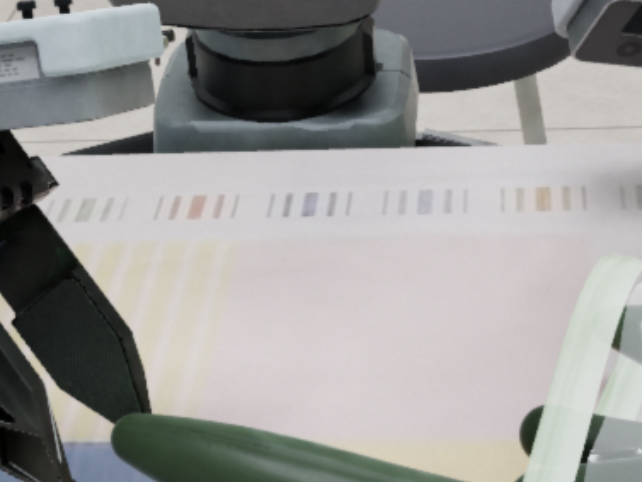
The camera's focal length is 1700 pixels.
**Tell me the distance between the surface at 276,416 and the surface at 120,259. Answer in meters.**
The distance from the surface at 276,416 to the surface at 120,259 is 0.136 m.

**Tell me the distance between the surface at 269,40 and the surface at 38,467. Answer in meters.**
The distance from the surface at 269,40 to the surface at 38,467 is 0.391 m.

**Tell me the distance between the surface at 479,82 and the surface at 617,7. Answer in meters.**
The distance from the surface at 479,82 to the surface at 617,7 is 0.924 m.

**What's the z-distance of the surface at 120,259 from the camera in meters?**
The surface at 120,259 sits 0.709 m from the camera.

**is the surface at 617,7 nearer to camera compared to the surface at 38,467**
No

**Along the viewing direction, how far away is the surface at 118,22 in meters?**
From where the picture was taken, the surface at 118,22 is about 0.450 m away.

